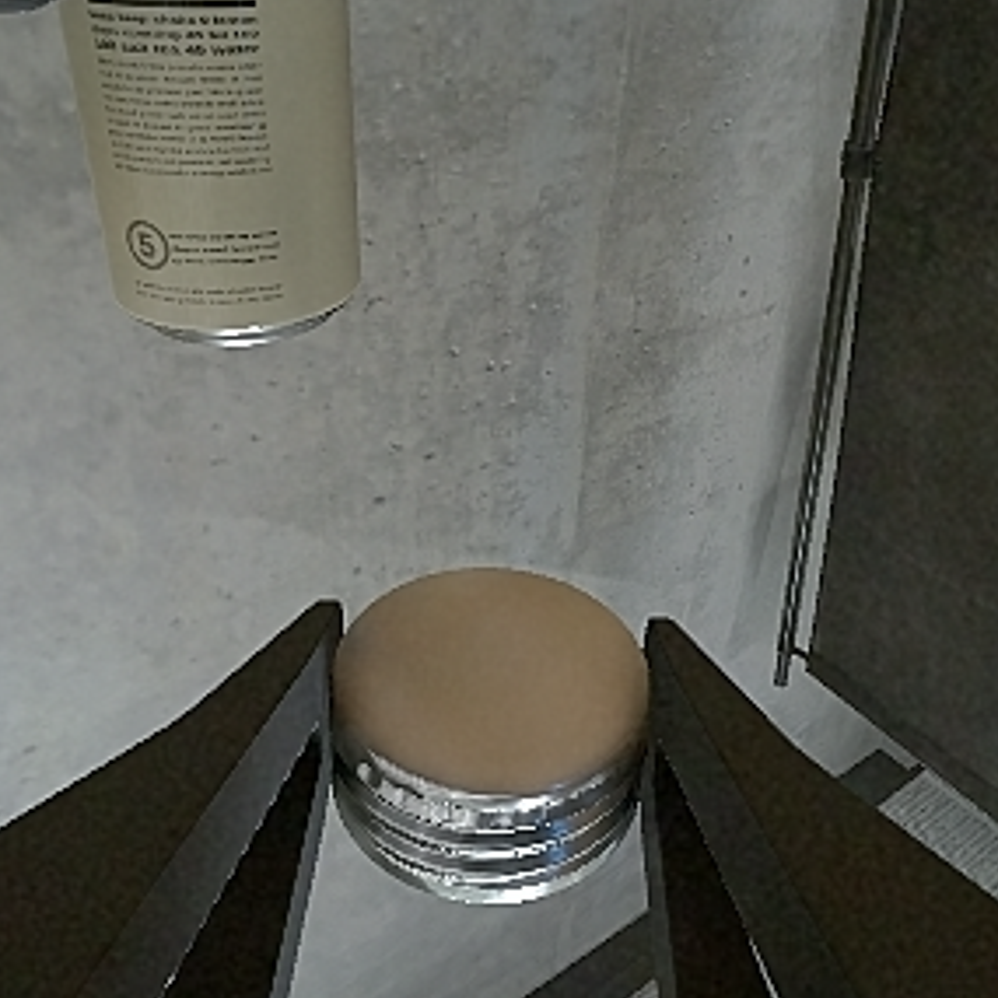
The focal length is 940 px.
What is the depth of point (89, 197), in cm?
56.3
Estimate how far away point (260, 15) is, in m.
0.201
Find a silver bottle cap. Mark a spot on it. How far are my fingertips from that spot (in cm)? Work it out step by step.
Where the fingertips would meet: pixel (492, 648), depth ~ 11.6 cm
Silver bottle cap: pixel (467, 681), depth ~ 10.6 cm
Ahead = object depth - fingertip depth = 10.6 - 11.6 = -1.0 cm
Right of the fingertips ~ -0.3 cm
Down from the fingertips ~ 0.2 cm
Distance = sqrt(ahead**2 + right**2 + down**2) = sqrt((-1.0)**2 + (-0.3)**2 + 0.2**2) = 1.1 cm
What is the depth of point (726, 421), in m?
1.059
